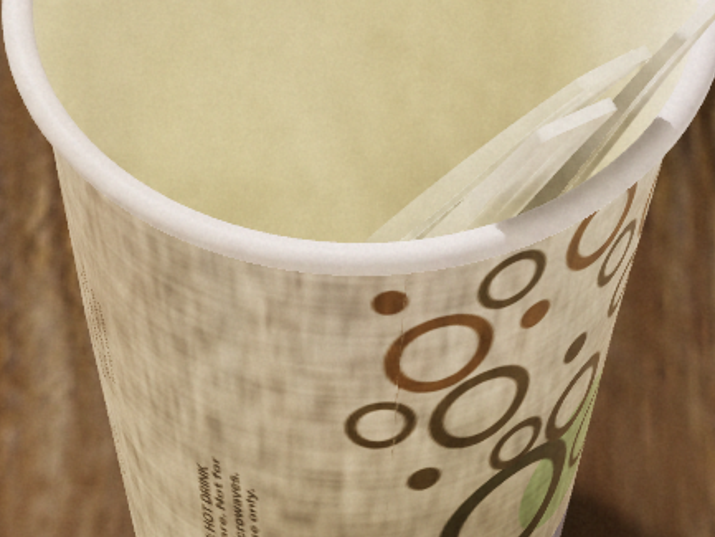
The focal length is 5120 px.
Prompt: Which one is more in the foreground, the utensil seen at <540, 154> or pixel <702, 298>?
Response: the utensil seen at <540, 154>

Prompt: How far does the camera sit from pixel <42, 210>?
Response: 29.6 inches

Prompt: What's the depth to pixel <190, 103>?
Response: 26.8 inches

